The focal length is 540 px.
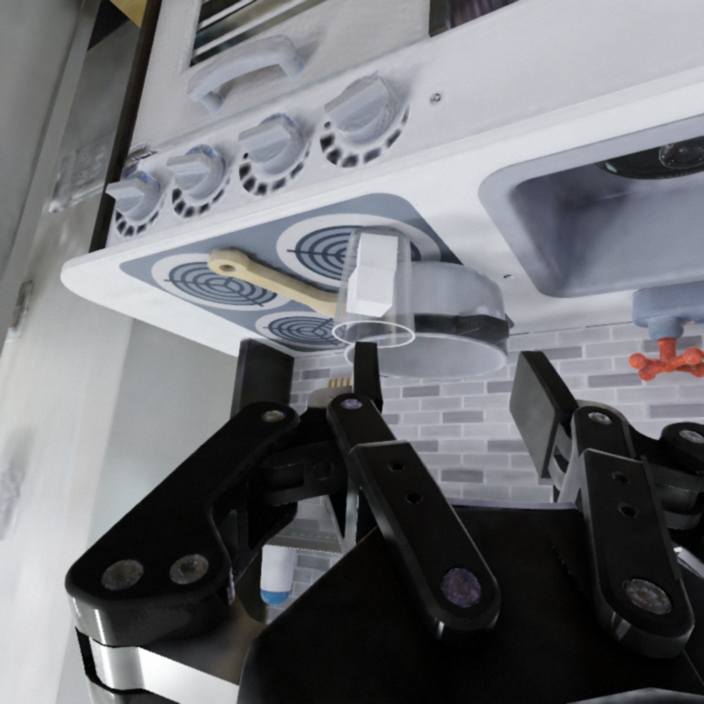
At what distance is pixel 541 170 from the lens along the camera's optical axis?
27.5 centimetres

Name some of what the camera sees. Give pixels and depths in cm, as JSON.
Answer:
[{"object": "wooden utensil", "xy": [261, 275], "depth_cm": 40.9}, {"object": "red tap handle", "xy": [649, 372], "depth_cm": 41.0}, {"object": "clear glass", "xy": [385, 287], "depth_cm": 32.5}, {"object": "hob knob", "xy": [198, 177], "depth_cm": 39.1}]

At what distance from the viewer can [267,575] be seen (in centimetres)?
52.1

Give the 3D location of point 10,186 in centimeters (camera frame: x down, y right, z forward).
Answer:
(-23.0, -47.4, 74.8)

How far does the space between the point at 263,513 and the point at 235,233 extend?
0.910 ft

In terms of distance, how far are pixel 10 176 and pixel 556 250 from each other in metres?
0.74

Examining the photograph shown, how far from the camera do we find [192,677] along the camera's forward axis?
0.07 meters

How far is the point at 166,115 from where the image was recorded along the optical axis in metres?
0.46

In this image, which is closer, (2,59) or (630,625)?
(630,625)

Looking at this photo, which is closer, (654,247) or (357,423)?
(357,423)

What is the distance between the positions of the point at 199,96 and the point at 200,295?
0.16 metres

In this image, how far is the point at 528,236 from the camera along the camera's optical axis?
0.34 metres

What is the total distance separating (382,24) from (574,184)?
178mm

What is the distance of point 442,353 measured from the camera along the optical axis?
1.556 ft

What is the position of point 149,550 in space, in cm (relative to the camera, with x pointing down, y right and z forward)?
(3.0, -3.1, 8.2)

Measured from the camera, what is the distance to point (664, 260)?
1.257 ft

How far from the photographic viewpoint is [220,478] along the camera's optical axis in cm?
9.7

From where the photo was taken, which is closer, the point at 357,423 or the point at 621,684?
the point at 621,684
